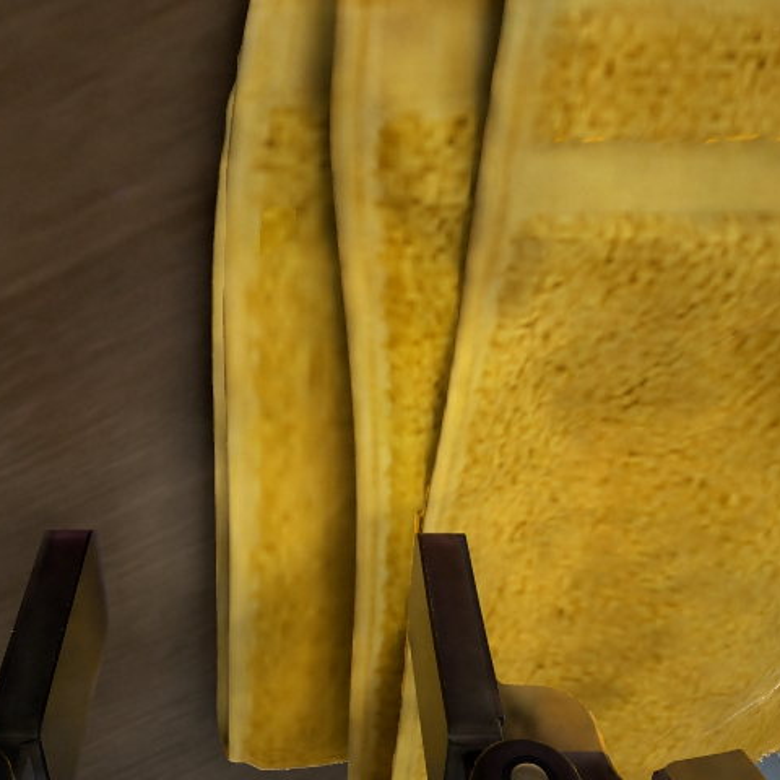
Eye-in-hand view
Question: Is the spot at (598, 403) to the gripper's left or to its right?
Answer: right

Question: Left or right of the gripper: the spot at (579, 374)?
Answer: right

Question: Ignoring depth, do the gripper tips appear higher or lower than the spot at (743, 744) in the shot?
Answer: Higher.

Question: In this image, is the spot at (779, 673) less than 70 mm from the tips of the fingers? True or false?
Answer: False.

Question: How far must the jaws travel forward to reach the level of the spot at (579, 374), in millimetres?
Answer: 13

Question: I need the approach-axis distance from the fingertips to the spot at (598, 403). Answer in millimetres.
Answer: 15

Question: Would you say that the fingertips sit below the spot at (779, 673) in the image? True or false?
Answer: False.

